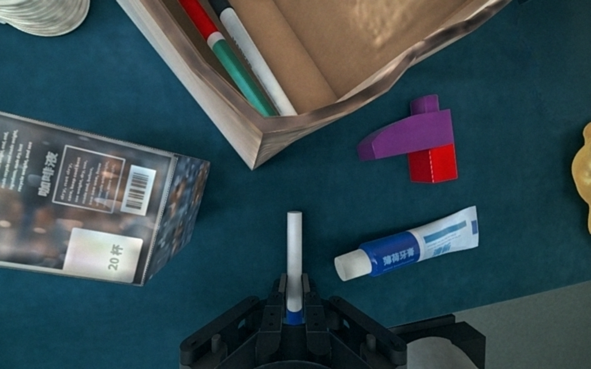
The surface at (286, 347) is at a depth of 0.108 meters.
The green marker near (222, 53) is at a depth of 0.168 meters.
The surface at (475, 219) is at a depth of 0.256 meters.
